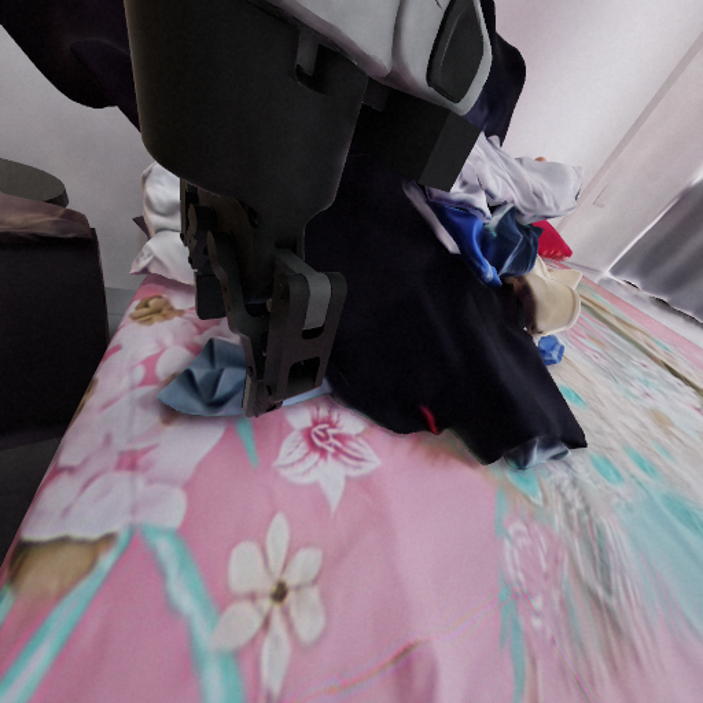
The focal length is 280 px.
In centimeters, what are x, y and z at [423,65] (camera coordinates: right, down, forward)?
(2.5, -9.9, 9.5)

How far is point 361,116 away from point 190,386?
0.592 ft

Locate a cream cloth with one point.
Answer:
(558, 305)

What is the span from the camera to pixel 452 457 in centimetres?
23.2

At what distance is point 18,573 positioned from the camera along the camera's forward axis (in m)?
0.11

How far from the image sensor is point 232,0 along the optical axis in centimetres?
6.4

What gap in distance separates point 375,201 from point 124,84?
286 mm

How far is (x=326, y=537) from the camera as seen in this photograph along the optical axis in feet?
0.50

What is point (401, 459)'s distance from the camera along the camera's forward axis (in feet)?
0.69

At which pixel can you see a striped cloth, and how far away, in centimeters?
(25,225), 39.6 centimeters

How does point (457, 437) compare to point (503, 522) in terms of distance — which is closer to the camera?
point (503, 522)

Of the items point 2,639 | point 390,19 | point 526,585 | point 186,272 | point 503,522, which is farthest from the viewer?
point 186,272

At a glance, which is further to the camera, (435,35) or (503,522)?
(503,522)

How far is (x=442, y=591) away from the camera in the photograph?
15.6 cm

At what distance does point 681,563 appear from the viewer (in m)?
0.23

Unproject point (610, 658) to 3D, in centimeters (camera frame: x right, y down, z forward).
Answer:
(15.2, 18.0, 16.2)

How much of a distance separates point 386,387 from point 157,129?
0.22 metres

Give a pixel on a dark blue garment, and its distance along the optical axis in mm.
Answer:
[519,256], 330 mm

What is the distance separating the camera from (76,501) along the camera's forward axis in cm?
12.7

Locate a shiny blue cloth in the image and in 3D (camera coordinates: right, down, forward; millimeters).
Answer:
[466, 231], at (117, -123, 282)

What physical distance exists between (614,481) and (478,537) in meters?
0.21
